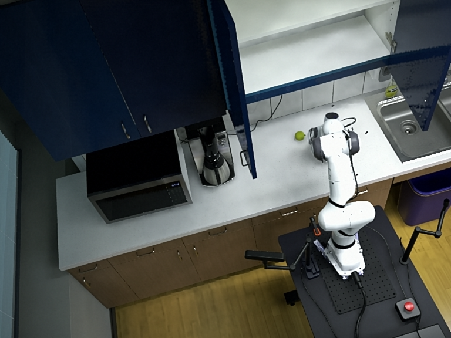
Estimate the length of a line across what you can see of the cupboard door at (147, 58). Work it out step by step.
Actual size ≈ 43.3 cm
Edge pixels: (110, 69), (211, 41)
Apparent size = √((211 − 110)² + (69 − 41)²) = 105 px
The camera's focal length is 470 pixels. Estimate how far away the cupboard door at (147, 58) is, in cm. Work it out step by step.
Distance = focal length × actual size ÷ apparent size = 470 × 43.3 ÷ 105 = 193.8 cm
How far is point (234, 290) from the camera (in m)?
3.289
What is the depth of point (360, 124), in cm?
288.0
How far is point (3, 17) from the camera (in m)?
1.642
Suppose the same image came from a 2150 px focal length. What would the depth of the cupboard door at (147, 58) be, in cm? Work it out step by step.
Distance = focal length × actual size ÷ apparent size = 2150 × 43.3 ÷ 105 = 886.6 cm
